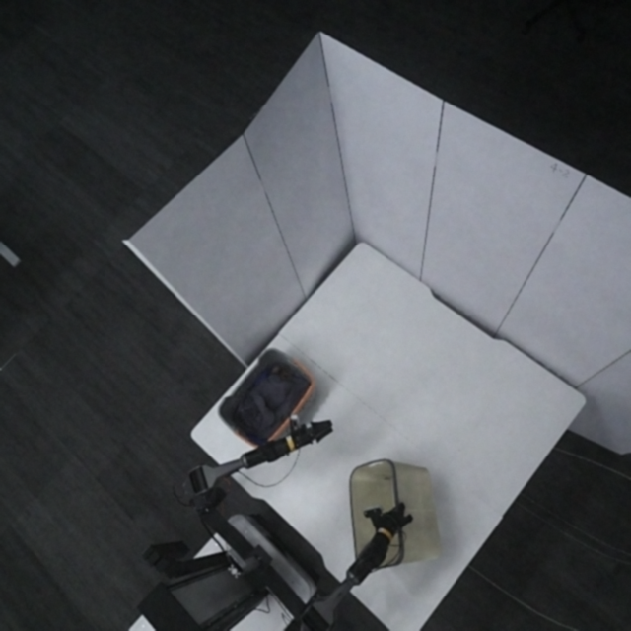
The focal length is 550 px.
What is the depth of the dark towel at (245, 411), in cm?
249.5
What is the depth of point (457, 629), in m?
2.664
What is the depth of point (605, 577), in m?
2.657
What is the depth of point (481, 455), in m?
2.217
